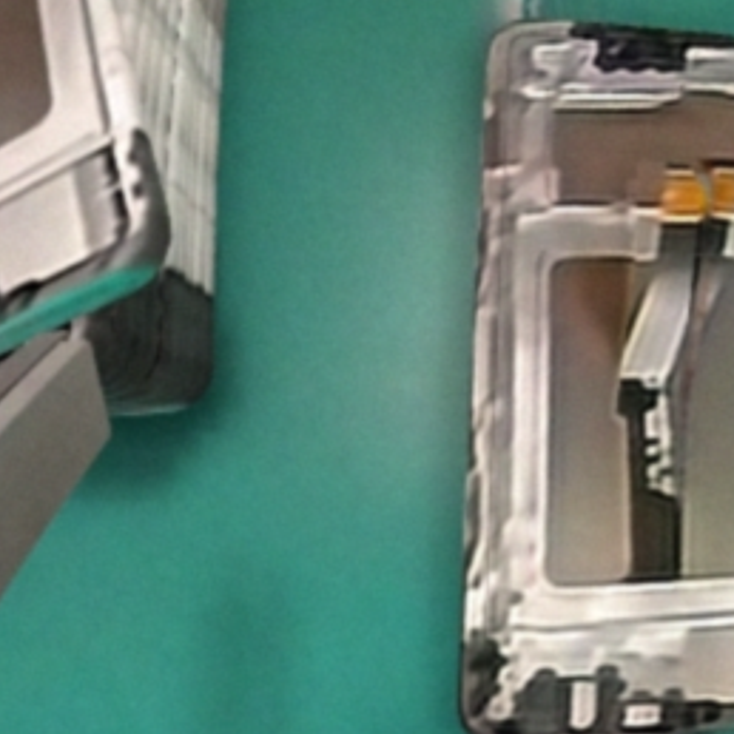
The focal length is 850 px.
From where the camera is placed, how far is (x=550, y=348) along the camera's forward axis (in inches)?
6.87

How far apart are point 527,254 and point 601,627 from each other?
0.263ft

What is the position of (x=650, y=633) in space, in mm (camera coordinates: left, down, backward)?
(-57, 54, -159)

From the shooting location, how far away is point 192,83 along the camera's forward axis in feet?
0.59

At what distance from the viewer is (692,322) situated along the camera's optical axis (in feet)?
0.56

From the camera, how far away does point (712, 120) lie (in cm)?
18.0

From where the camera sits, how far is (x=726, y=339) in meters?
0.17

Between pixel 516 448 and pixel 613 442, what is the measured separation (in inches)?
0.80

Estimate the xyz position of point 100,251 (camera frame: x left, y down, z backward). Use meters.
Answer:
(0.042, -0.018, -0.129)

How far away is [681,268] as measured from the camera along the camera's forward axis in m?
0.17

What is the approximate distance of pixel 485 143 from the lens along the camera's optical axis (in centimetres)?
18.3

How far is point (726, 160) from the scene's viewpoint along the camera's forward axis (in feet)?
0.58

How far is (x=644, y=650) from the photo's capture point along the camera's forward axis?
0.519 feet

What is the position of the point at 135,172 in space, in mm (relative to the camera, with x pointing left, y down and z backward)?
(37, -31, -129)
